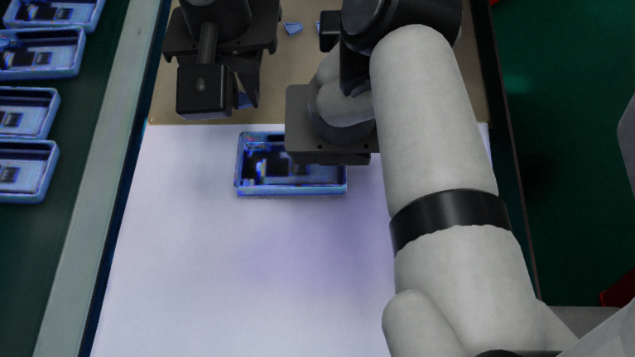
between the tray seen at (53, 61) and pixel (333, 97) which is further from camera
the tray seen at (53, 61)
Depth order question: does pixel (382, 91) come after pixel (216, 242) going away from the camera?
no
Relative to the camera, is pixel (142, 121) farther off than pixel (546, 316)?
yes
